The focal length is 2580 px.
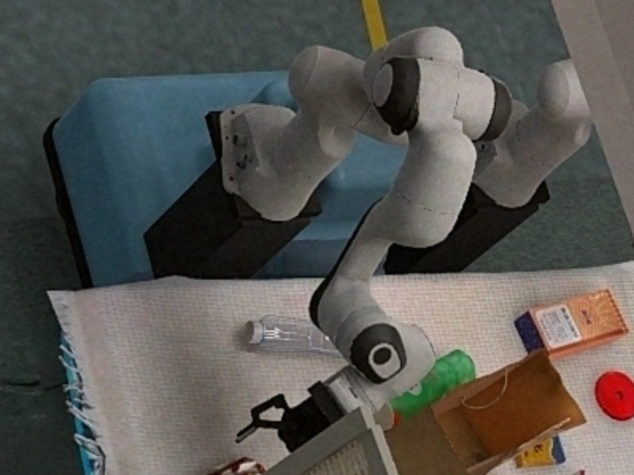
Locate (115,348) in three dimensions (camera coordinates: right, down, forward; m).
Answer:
(-0.331, 0.183, 4.230)

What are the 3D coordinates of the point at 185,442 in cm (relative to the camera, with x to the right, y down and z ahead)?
(-21.6, 33.5, 421.7)

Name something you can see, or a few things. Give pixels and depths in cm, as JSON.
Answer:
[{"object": "orange cookie box", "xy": [580, 324], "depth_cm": 465.0}, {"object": "red round disc", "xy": [622, 407], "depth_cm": 467.0}, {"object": "brown paper bag", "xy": [464, 439], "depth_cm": 448.8}]

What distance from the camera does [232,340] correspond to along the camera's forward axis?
4.345 m

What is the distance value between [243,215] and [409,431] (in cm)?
50.9

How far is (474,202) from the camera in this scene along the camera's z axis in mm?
4709

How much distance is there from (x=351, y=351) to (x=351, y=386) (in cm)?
8.1

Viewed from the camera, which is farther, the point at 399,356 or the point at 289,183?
the point at 289,183

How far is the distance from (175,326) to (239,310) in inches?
5.11

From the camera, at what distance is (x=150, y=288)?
169.77 inches

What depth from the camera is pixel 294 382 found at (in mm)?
4370

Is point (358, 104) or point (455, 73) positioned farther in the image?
point (358, 104)

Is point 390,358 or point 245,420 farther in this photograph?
point 245,420

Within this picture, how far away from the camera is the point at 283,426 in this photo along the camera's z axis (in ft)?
13.318

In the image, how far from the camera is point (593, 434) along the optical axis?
4.631 meters

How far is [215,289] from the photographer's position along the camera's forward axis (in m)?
4.373

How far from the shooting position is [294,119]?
4328 mm

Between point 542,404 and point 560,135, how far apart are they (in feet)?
1.654
